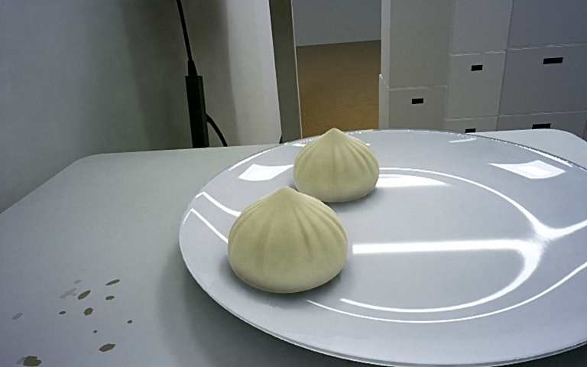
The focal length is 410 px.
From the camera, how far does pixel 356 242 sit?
0.963 feet

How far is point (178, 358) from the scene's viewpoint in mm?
220

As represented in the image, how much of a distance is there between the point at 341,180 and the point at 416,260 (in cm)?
9.7

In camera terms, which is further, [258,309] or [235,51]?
[235,51]

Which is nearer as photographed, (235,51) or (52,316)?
(52,316)

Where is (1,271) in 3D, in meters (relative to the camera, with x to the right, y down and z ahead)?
(-0.219, 0.066, 0.310)

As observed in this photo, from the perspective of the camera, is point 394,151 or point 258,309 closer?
point 258,309

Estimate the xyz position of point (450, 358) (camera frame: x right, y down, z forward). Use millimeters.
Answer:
(67, 75, 177)

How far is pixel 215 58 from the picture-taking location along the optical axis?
1209mm

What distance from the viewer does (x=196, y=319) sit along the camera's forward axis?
0.808 ft

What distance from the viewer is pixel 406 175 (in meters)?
0.388

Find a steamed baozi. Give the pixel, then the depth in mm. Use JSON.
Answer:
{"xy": [289, 225], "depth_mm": 240}

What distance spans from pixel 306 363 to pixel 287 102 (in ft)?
4.273

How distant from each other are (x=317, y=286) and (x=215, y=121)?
989mm

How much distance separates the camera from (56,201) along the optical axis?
0.416m

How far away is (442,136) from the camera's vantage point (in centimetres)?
41.8

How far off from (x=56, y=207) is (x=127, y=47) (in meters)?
0.370

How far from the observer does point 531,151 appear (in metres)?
0.361
